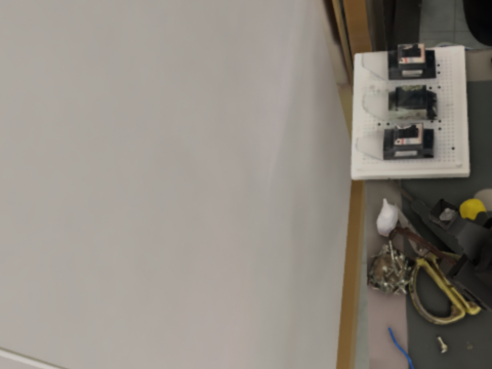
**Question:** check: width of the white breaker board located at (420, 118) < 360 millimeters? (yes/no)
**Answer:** Yes

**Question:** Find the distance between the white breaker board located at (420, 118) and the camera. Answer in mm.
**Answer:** 1011 millimeters

